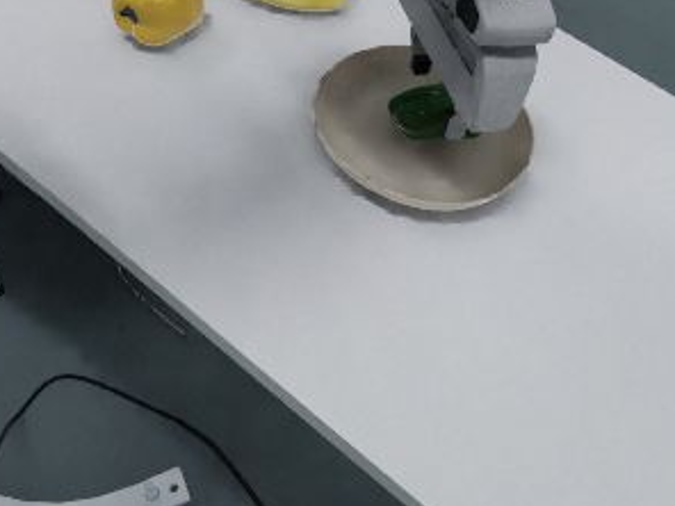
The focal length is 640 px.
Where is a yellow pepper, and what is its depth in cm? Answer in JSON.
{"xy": [151, 12], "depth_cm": 62.9}
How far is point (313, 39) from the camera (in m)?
0.727
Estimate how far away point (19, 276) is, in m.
1.358
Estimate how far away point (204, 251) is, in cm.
53.8
